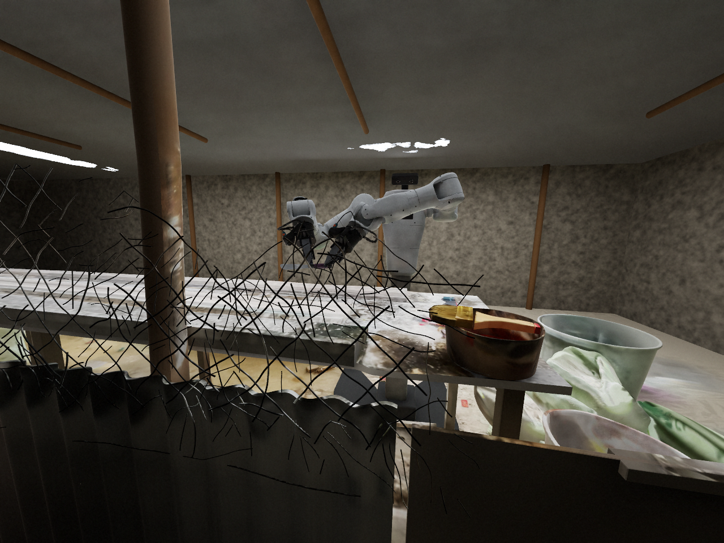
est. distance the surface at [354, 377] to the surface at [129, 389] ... 56.6 in.
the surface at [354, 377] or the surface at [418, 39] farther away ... The surface at [354, 377].
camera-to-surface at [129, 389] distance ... 16.4 in.
